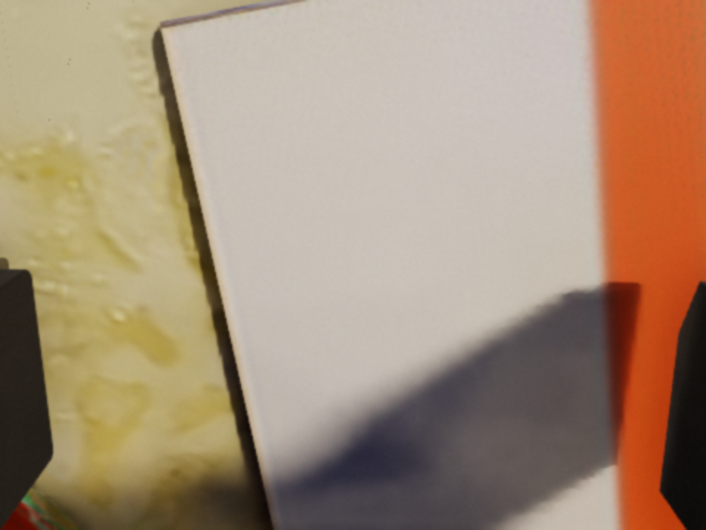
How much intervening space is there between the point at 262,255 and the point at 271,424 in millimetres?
23

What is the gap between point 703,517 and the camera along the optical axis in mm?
67

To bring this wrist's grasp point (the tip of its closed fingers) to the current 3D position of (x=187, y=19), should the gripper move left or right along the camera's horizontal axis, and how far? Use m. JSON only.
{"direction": "left", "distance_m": 0.018}

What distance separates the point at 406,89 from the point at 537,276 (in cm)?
2.7

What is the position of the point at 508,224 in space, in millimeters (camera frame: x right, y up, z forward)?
(18, 5, 80)

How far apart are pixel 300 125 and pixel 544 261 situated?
0.032 meters

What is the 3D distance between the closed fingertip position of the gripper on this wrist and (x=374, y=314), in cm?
1.2

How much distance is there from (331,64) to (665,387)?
0.056 meters

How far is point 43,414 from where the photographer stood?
7.3 cm

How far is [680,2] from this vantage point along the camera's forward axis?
0.073 metres

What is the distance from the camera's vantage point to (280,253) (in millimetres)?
81

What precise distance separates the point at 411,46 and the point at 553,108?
1.7cm

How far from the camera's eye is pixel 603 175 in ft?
0.257

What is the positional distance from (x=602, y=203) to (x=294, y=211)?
0.115 ft

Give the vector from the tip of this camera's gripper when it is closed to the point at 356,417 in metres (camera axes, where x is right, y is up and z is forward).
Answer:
(0.001, -0.008, 0.014)

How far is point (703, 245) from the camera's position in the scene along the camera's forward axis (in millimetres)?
81

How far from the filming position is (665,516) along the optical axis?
0.298ft

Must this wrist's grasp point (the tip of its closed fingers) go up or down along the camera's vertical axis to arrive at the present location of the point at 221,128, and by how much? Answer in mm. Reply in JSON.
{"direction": "up", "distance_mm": 27}

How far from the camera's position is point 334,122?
3.00 inches

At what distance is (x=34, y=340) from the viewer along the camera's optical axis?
2.76 inches

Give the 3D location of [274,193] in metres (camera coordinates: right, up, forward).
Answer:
(-0.009, 0.008, 0.078)

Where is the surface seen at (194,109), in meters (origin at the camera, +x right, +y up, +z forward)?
(-0.018, 0.017, 0.076)
